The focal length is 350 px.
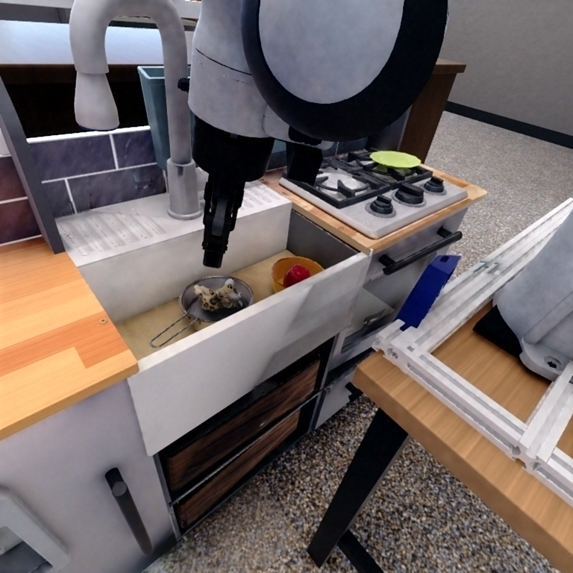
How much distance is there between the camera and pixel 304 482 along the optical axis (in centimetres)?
74.0

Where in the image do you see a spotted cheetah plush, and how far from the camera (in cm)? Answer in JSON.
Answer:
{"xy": [227, 297], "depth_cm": 46.1}

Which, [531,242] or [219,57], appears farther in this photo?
[531,242]

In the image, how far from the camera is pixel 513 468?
26.3 centimetres

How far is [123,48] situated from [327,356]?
2.164ft

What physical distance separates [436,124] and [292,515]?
128.4 cm

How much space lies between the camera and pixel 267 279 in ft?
1.811

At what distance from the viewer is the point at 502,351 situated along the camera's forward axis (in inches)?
14.05

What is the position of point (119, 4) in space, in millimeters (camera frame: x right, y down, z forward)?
(-138, -234, 292)

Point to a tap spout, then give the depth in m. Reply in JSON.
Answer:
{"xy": [95, 89], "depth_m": 0.301}

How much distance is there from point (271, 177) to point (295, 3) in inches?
19.17

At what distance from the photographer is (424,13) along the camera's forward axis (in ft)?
0.475

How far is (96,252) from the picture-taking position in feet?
1.328

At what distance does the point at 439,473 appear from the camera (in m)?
0.787

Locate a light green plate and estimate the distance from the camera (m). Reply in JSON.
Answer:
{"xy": [396, 163], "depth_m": 0.642}

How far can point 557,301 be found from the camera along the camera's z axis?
316 mm

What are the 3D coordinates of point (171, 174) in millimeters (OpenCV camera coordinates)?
(-146, -143, 449)

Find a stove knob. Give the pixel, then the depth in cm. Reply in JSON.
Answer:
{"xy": [379, 204], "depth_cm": 52.9}

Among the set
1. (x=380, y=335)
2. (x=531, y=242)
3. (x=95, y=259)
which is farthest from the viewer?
(x=531, y=242)

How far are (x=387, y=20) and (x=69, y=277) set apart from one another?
1.194 ft

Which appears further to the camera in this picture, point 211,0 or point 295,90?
point 211,0
